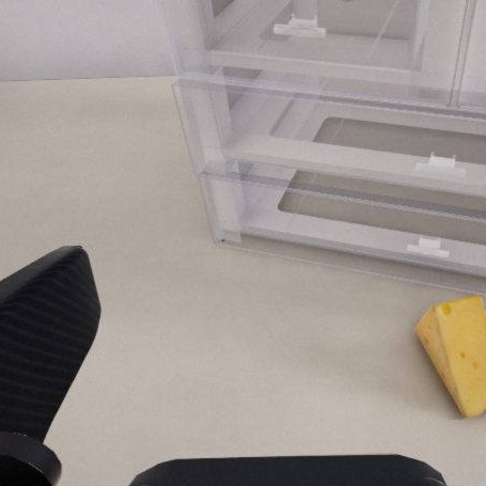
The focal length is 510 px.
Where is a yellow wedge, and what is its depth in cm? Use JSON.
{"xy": [456, 351], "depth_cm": 30.7}
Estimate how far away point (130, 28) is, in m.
0.607
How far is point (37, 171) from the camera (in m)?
0.504
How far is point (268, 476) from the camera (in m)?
0.031
